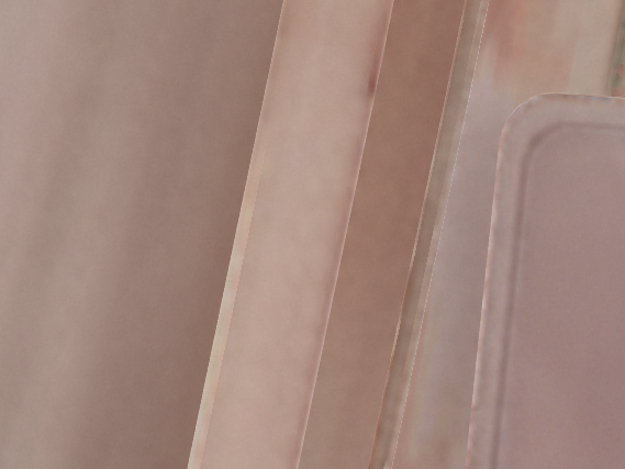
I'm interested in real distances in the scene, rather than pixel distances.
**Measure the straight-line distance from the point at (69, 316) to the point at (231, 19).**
73mm.

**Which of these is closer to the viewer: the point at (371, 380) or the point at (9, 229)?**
The point at (9, 229).

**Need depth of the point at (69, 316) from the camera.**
1046mm.

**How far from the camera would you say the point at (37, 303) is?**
1030mm.

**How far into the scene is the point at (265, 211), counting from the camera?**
977mm.

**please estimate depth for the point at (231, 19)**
1077mm.

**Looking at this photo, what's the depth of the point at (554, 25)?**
1120mm.

